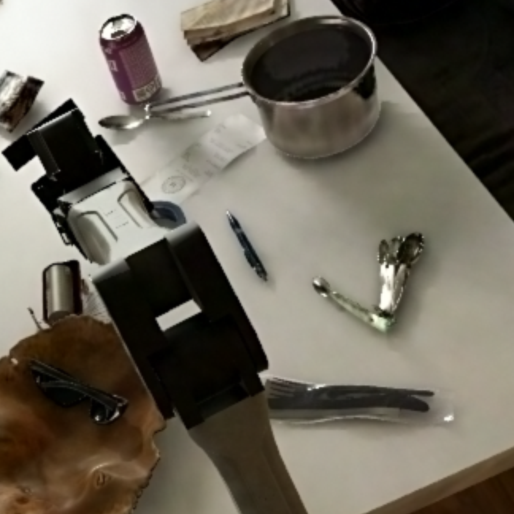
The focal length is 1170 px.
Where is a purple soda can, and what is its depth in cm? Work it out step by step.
Pixel: (145, 81)
Endpoints: (114, 16), (145, 102)
Apparent span = √((145 − 114)² + (102 − 16)²) = 91 px
Physical span ≈ 13.0 cm
Distance = focal length × physical span ÷ apparent span = 1170 × 13.0 ÷ 91 = 167.1 cm
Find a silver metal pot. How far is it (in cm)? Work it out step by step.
Pixel: (300, 73)
Endpoints: (247, 52), (310, 158)
Apparent span = √((310 − 247)² + (158 − 52)²) = 123 px
Physical span ≈ 16.3 cm
Distance = focal length × physical span ÷ apparent span = 1170 × 16.3 ÷ 123 = 155.0 cm
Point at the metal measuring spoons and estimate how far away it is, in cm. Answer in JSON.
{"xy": [398, 248], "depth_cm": 137.5}
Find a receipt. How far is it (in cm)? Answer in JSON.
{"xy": [222, 141], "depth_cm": 160.3}
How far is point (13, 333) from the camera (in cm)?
151.1
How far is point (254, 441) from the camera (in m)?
0.888
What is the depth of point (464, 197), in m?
1.405
